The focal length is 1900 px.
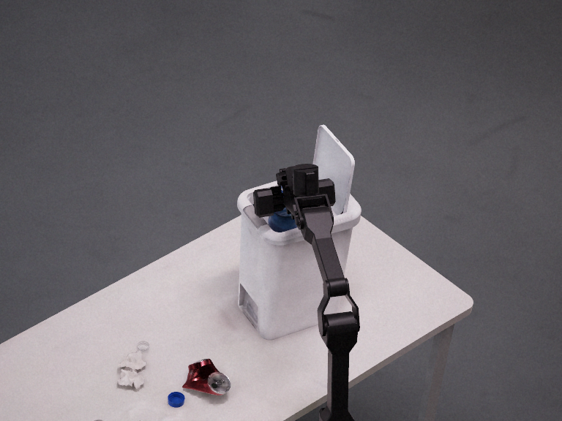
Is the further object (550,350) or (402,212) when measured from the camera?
(402,212)

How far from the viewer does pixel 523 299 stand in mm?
5885

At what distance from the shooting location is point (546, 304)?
5.874 m

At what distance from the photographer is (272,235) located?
14.257 feet

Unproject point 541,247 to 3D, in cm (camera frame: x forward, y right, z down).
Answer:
(608.4, 83.3, 11.8)

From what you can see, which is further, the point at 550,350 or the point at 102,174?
the point at 102,174

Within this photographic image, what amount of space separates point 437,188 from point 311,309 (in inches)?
70.48

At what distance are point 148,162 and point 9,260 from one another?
0.660 m

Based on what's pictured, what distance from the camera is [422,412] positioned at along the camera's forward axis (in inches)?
195.15

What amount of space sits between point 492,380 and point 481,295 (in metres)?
0.372

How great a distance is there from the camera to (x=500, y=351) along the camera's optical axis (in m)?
5.694

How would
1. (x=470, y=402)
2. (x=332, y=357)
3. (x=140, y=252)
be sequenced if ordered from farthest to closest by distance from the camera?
1. (x=140, y=252)
2. (x=470, y=402)
3. (x=332, y=357)

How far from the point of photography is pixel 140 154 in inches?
248.15

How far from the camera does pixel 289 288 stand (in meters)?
4.480

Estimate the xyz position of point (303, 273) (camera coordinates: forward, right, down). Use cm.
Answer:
(447.2, 5.3, 14.9)

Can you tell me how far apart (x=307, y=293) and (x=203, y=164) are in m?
1.822

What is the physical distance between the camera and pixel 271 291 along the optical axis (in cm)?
446.3
